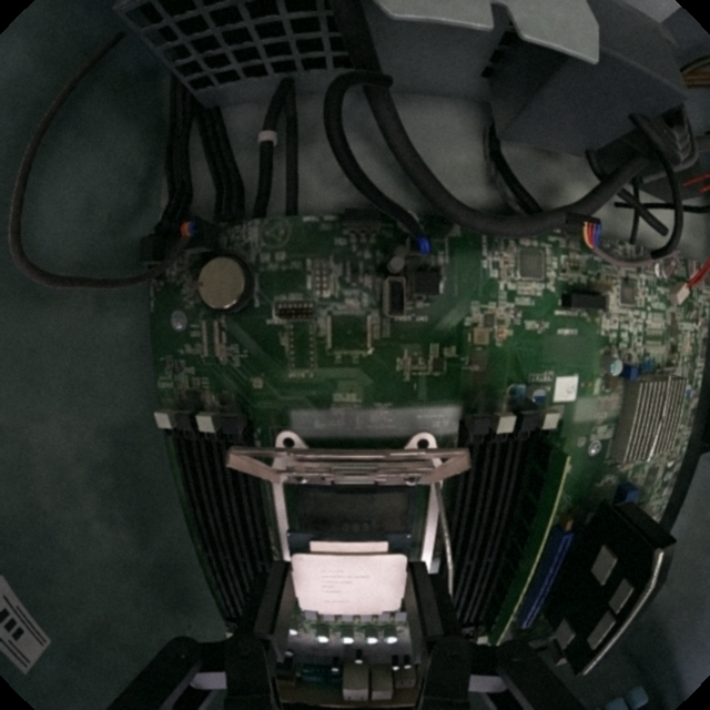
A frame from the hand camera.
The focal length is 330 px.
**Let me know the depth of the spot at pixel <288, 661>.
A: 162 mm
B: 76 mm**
A

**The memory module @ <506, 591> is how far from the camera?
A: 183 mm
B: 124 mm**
B

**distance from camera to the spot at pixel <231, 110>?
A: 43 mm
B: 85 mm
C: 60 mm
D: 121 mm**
D

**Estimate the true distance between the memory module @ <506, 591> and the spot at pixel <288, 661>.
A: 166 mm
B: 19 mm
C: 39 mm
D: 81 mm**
A

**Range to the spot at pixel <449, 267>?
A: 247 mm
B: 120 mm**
B

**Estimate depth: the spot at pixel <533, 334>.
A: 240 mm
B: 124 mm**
B

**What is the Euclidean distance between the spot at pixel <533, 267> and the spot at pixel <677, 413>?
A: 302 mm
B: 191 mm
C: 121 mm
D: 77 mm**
C

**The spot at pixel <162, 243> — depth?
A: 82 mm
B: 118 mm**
B

